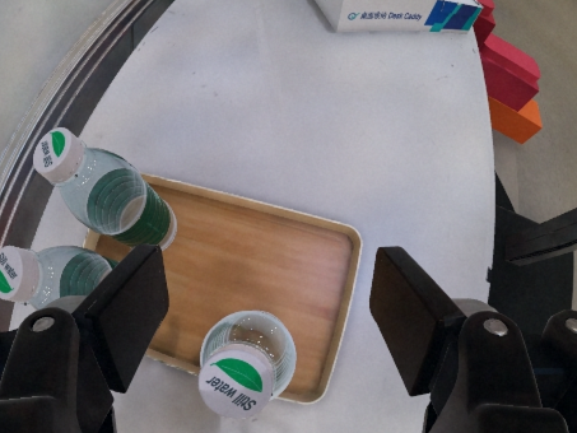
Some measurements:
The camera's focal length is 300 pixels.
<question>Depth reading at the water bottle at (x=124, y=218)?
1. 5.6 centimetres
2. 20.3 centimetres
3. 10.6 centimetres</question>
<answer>2.</answer>
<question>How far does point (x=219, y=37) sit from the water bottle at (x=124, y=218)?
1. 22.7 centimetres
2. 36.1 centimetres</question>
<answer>2.</answer>
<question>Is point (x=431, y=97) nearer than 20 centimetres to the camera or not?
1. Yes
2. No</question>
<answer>2.</answer>
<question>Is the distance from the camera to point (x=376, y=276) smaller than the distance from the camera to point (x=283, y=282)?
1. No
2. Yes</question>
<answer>2.</answer>
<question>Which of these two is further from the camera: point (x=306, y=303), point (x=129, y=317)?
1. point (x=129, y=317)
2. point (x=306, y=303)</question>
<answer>2.</answer>
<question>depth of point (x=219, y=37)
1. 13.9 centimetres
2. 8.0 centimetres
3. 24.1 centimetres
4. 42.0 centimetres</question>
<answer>4.</answer>
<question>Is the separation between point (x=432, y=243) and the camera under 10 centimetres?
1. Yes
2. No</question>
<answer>2.</answer>
